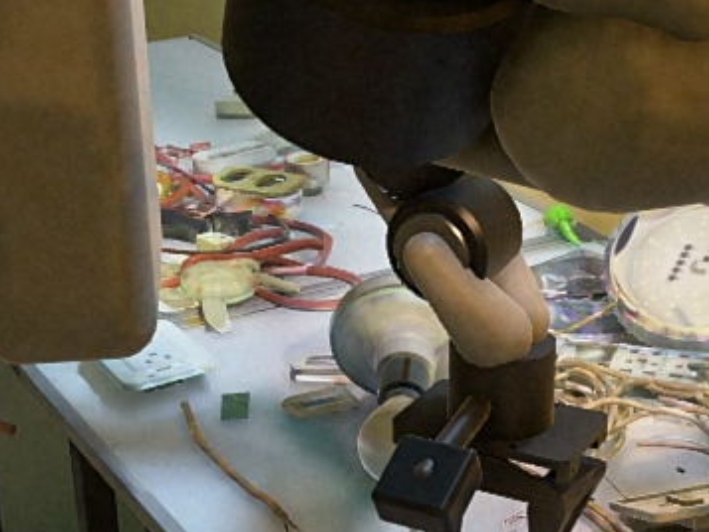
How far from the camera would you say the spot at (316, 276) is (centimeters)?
about 139.6 cm
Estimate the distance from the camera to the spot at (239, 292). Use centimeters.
about 131.9 cm
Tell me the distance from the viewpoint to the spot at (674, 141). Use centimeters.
about 40.6 cm
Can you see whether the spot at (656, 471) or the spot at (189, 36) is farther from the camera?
the spot at (189, 36)
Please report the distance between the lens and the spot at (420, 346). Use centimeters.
about 108.3 cm
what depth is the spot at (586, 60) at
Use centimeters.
about 40.2 cm
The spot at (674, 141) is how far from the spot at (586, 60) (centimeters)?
about 3.2 cm
